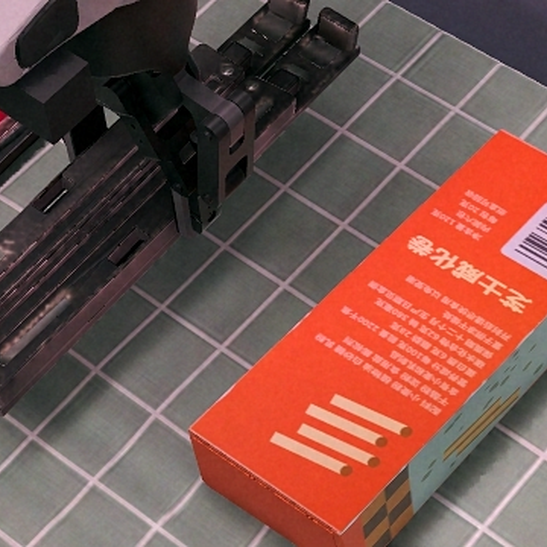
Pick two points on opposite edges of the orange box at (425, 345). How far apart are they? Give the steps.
Real size ~ 9.5 cm
Edges: (353, 270), (498, 421)
Size in the image = sqrt((498 - 353)**2 + (421 - 270)**2) = 209 px
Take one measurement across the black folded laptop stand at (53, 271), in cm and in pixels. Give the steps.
Real size ~ 6.3 cm
Edges: (7, 223), (98, 318)
Size in the image = sqrt((98 - 7)**2 + (318 - 223)**2) = 132 px
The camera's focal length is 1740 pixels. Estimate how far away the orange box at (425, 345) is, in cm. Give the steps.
Distance from the camera = focal length * real size / size in the image = 1740 * 9.5 / 209 = 79.1 cm
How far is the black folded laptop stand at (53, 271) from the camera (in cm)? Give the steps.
Distance from the camera = focal length * real size / size in the image = 1740 * 6.3 / 132 = 83.0 cm
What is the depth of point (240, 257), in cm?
86.3
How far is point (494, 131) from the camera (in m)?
0.900
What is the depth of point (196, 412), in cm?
81.2
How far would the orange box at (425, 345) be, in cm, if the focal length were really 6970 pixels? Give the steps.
Distance from the camera = focal length * real size / size in the image = 6970 * 9.5 / 209 = 316.8 cm
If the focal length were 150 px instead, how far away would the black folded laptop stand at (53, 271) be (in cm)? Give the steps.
Distance from the camera = focal length * real size / size in the image = 150 * 6.3 / 132 = 7.2 cm
